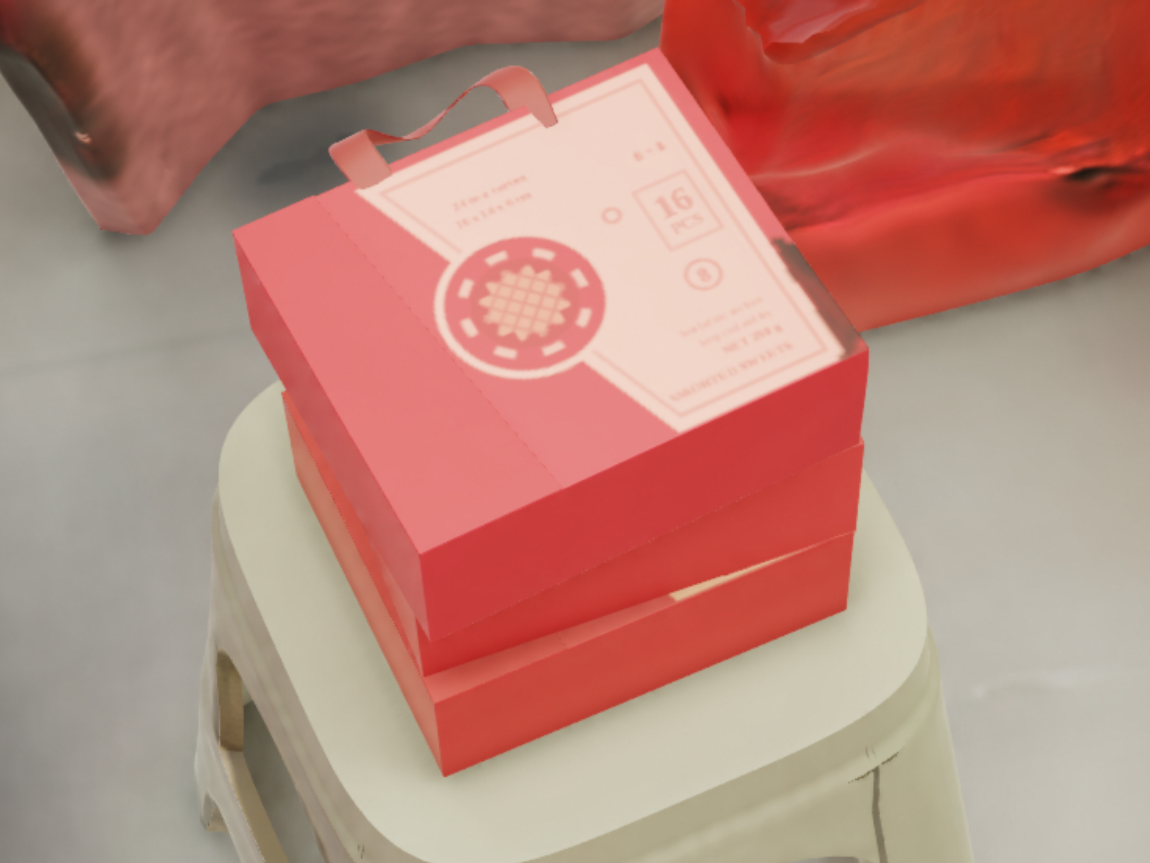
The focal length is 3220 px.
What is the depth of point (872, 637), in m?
1.163
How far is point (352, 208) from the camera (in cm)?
106.5
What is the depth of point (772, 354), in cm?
102.3
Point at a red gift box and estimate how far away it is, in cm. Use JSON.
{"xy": [614, 271], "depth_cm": 104.4}
